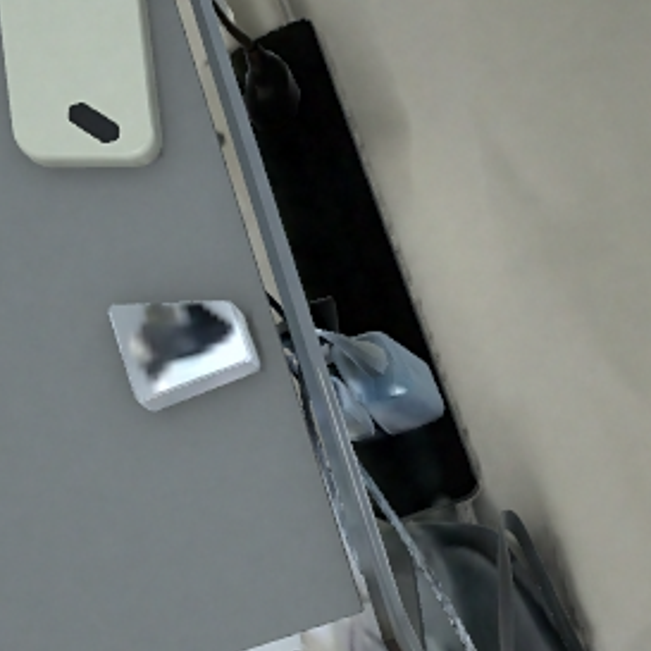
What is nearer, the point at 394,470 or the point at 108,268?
the point at 108,268

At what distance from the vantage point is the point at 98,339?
43.5 centimetres

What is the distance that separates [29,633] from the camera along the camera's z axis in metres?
0.40

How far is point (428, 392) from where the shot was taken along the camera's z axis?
1.699 feet

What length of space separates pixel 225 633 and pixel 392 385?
153 mm

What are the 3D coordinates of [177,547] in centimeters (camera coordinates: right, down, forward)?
(-5.3, 8.0, 39.9)

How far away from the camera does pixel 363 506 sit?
1.280 feet

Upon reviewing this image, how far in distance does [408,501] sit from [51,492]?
0.595 feet

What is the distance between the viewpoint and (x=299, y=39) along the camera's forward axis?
2.064ft

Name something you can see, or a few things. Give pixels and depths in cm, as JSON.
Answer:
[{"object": "small shiny box", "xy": [163, 339], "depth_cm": 41.0}]

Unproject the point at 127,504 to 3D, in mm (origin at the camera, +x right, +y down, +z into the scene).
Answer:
(-73, 66, 410)

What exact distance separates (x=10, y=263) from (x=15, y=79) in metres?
0.08

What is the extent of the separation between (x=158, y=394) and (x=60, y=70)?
6.21 inches

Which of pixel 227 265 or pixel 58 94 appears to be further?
pixel 58 94

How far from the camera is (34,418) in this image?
431mm

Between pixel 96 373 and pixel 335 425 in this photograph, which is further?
pixel 96 373

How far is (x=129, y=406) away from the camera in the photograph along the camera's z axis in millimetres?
422

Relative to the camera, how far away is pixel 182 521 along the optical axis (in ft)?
1.32
